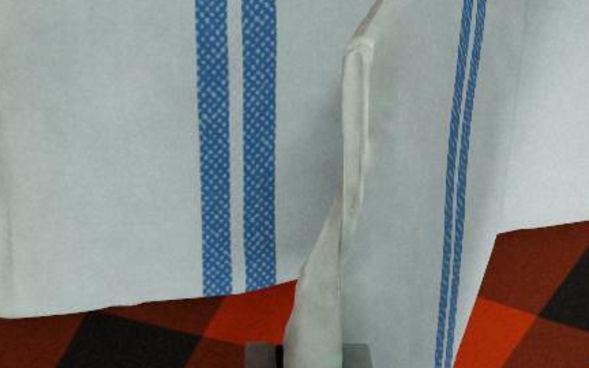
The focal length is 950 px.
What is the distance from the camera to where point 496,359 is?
0.360 meters

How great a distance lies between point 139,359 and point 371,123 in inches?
7.61

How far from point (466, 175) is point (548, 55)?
0.271 ft

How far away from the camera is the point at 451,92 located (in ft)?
0.632

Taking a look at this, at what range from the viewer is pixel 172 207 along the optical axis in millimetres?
282

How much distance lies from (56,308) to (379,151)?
0.523ft

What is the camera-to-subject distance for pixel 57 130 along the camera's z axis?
261 mm

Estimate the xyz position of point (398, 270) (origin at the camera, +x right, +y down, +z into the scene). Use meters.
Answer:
(0.020, 0.017, 0.183)

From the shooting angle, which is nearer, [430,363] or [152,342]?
[430,363]

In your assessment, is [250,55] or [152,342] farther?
[152,342]

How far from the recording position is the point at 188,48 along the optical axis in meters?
0.262

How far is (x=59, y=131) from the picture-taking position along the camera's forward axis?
0.261m

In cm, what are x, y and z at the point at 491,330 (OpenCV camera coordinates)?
(7.3, 5.4, 35.3)

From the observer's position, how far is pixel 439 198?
0.200m

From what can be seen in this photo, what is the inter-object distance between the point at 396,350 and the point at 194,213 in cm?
10.8

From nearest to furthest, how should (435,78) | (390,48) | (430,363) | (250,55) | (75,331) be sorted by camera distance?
(390,48)
(435,78)
(430,363)
(250,55)
(75,331)

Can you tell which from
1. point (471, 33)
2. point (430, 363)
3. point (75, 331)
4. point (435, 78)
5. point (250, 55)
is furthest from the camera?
point (75, 331)

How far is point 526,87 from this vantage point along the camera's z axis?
0.976 feet

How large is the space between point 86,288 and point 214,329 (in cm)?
4.9

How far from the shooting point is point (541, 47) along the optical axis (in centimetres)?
29.1

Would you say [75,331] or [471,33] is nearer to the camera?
[471,33]

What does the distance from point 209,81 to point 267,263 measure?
0.066 meters

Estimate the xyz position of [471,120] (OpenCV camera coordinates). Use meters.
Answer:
(0.041, -0.015, 0.222)
